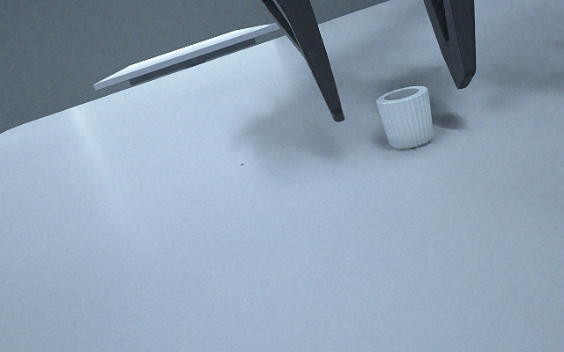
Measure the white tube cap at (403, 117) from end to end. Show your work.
Physical size: about 1.5 cm
Opposite edges: (382, 122), (430, 113)
Size in pixels = sqrt((430 - 382)^2 + (122 - 113)^2) = 49 px
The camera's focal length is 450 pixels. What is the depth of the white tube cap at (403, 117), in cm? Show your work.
Depth = focal length * physical size / size in pixels = 450 * 1.5 / 49 = 13.8 cm
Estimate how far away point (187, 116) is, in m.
0.341
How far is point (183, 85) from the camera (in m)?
0.578
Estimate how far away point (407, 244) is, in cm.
9.6
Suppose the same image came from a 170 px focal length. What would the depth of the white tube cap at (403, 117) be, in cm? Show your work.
Depth = focal length * physical size / size in pixels = 170 * 1.5 / 49 = 5.2 cm
